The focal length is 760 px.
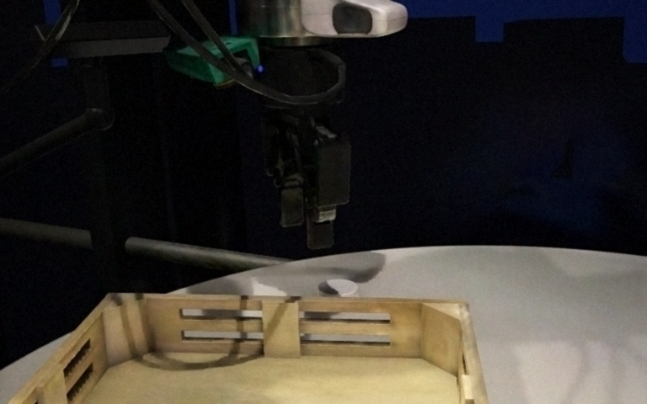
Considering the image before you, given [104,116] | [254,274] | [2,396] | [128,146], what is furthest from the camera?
[128,146]

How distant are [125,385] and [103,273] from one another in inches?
37.18

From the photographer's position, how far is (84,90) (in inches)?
55.06

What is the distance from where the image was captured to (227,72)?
45.0cm

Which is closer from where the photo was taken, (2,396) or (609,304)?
(2,396)

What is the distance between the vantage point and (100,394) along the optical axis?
0.58 metres

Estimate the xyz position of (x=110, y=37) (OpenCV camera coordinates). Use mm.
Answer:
(-264, -204, 945)

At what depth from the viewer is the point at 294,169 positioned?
0.64 meters

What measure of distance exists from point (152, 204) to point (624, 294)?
103.0 centimetres

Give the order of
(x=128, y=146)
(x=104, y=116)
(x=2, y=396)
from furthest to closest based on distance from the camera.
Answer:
(x=128, y=146) → (x=104, y=116) → (x=2, y=396)

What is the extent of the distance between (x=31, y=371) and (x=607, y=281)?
0.56 meters

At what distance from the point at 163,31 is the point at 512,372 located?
0.64 meters

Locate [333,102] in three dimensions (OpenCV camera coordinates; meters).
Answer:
(0.008, -0.082, 0.629)

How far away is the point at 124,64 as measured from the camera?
4.745ft

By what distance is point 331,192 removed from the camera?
24.20 inches

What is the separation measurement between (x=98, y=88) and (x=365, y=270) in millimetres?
428

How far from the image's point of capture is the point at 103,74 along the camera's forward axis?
98.0 centimetres

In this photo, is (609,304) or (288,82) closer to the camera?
(288,82)

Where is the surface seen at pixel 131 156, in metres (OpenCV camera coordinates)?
(-0.374, -0.090, 1.486)

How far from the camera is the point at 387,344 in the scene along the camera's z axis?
0.63 m

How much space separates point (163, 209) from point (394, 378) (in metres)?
1.06

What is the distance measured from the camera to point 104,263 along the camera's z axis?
1489mm

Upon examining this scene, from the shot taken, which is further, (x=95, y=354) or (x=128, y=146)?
(x=128, y=146)
